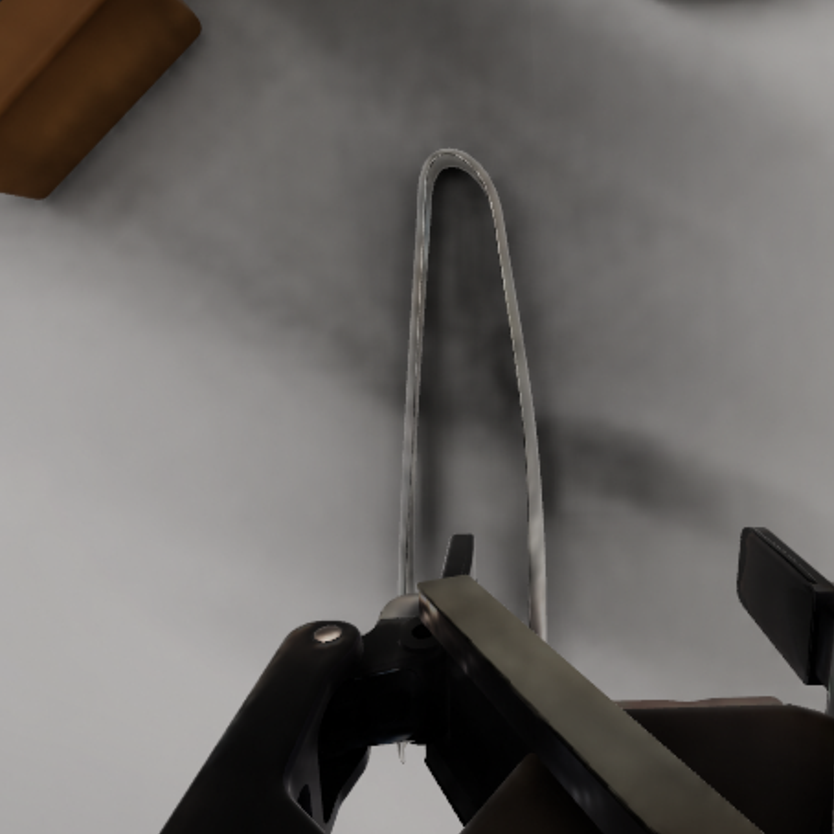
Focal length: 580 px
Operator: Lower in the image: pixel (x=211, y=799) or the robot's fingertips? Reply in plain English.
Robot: In the image, pixel (x=211, y=799) appears lower than the robot's fingertips.
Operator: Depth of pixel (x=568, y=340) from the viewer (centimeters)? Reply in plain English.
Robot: That's 22.0cm.
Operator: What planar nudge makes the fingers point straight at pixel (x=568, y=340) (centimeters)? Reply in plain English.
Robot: 0.4cm to the left and 5.5cm up, then it's aligned.
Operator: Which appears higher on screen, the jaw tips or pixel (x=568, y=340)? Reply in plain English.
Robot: In the image, pixel (x=568, y=340) appears higher than the jaw tips.
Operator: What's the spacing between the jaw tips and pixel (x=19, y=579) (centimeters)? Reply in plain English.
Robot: Around 24.1cm to pixel (x=19, y=579).
